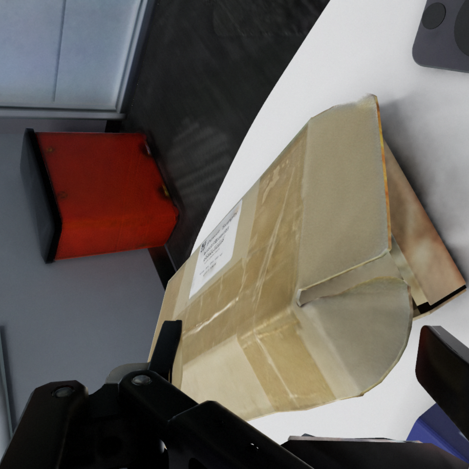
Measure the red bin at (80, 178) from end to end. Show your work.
Actual size ≈ 67.1 cm
Edges: (26, 197), (161, 176)
Apparent size = √((161 - 26)² + (197 - 176)²) = 137 px
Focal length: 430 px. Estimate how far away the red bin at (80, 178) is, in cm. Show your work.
Distance from the camera = focal length × actual size / apparent size = 430 × 67.1 / 137 = 210.6 cm
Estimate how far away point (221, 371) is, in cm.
24.8
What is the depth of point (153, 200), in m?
2.139
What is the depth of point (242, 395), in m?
0.235
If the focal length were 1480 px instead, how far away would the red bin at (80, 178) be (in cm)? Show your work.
Distance from the camera = focal length × actual size / apparent size = 1480 × 67.1 / 137 = 724.9 cm
